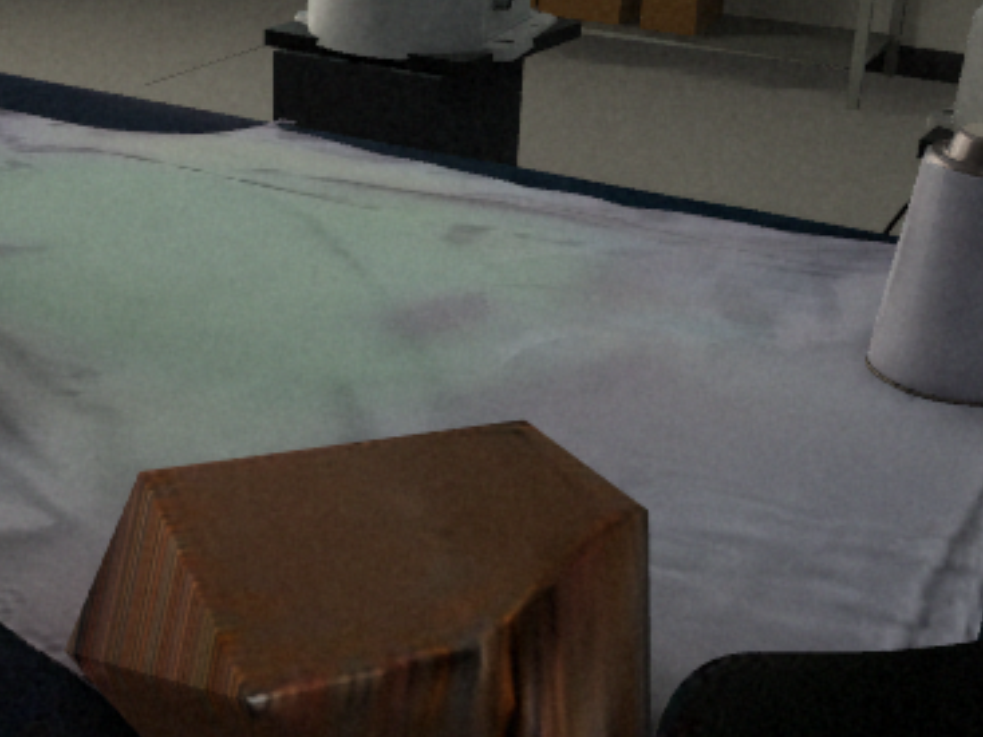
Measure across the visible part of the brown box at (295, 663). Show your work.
Real span ≈ 15.4 cm
Edges: (99, 690), (650, 616)
Span in pixels = √((650 − 99)² + (690 − 616)²) = 556 px
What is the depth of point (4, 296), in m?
0.787
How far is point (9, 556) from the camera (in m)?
0.569
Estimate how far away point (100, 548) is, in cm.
57.8
